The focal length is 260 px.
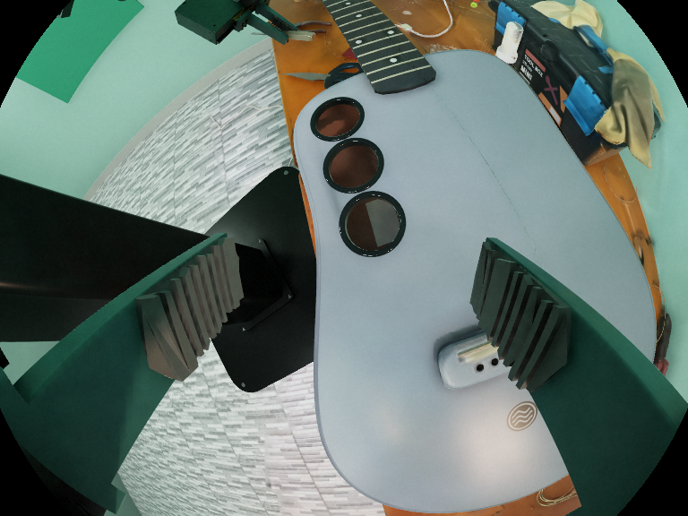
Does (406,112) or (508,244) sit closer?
(508,244)

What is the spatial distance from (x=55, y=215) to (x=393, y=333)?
14.12 inches

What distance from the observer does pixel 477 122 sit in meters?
0.164

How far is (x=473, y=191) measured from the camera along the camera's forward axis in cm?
16.1

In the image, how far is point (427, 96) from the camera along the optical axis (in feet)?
0.579

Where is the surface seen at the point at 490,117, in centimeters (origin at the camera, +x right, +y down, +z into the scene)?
(11.6, -11.1, 16.1)

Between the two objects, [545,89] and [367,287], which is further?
[545,89]

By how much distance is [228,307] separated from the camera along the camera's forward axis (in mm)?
76

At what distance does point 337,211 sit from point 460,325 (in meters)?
0.117

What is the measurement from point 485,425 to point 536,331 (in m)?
0.157

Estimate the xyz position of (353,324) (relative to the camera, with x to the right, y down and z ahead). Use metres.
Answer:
(0.007, 0.046, 0.175)

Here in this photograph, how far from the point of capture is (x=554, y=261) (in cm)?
14.0

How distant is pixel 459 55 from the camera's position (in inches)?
6.76

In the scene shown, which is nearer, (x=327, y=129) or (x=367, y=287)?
(x=367, y=287)

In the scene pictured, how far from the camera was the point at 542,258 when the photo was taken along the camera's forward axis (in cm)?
14.3

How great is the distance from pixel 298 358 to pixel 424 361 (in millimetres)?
465

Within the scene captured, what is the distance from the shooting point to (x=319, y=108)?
20.0cm

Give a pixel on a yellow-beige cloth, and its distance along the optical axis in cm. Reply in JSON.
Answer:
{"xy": [604, 130], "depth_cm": 13.3}
